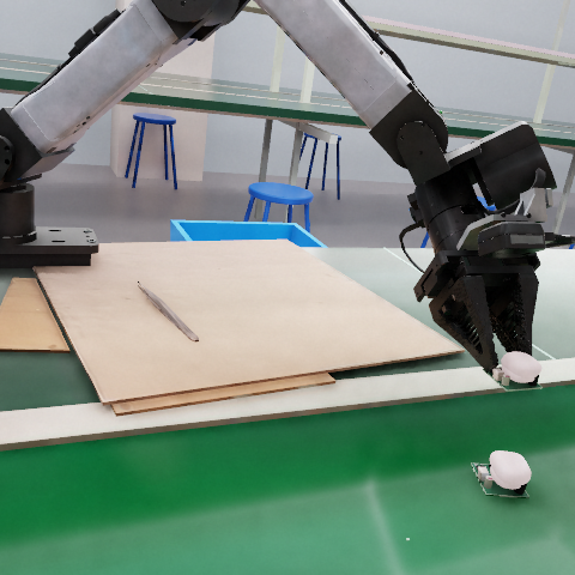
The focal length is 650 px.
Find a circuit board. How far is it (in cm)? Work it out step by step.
Pixel: (514, 472)
Edge pixels: (474, 472), (530, 475)
Size in the image = √((530 − 474)² + (475 − 472)²) = 56 px
True size ≈ 4.4 cm
Depth = focal length × true size / size in the image = 650 × 4.4 / 56 = 51.1 cm
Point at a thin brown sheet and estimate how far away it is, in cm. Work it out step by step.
Pixel: (307, 381)
Edge pixels: (112, 410), (332, 378)
Size in the image = √((332 − 112)² + (410 − 378)²) = 222 px
True size ≈ 19.9 cm
Depth = focal length × true size / size in the image = 650 × 19.9 / 222 = 58.3 cm
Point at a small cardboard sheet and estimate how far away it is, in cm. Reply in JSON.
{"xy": [36, 321], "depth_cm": 62.5}
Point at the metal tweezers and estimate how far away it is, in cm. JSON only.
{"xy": [147, 292], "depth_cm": 70.8}
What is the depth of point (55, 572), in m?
0.365
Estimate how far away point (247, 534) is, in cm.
41.4
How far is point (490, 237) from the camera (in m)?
0.524
